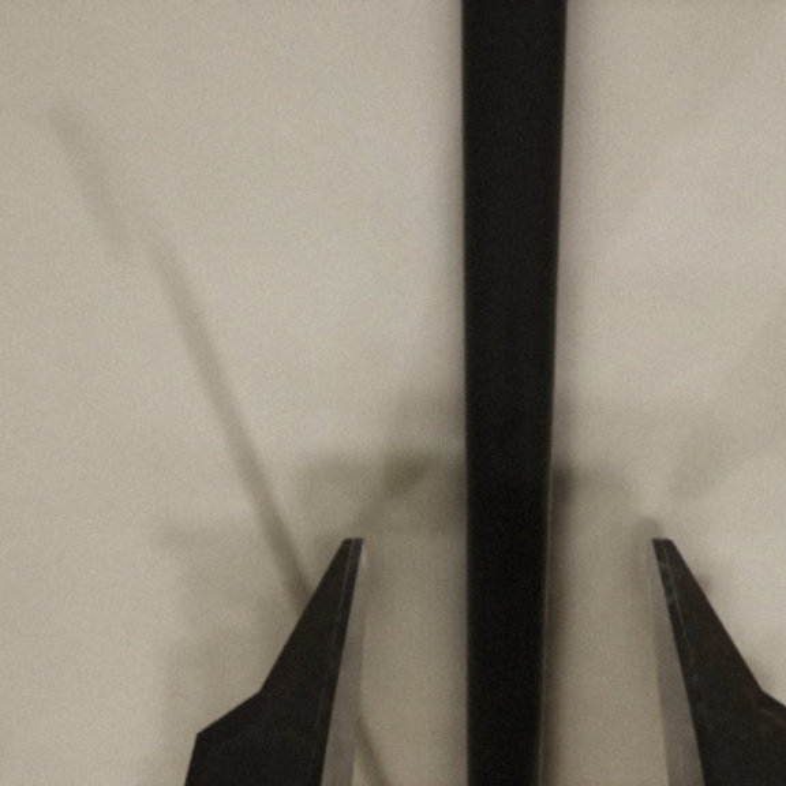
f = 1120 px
**is pixel [182, 397] left of the jaws**
yes

**What is the lateral distance, with direction, from the gripper tips to pixel [77, 56]? A rough figure will do.**
5 cm to the left

**Along the gripper's forward direction, how far do the fingertips have left to pixel [182, 397]? A rough figure will do.**
~1 cm

**What distance separates pixel [77, 56] from the camera? A rough figure will do.**
~12 cm

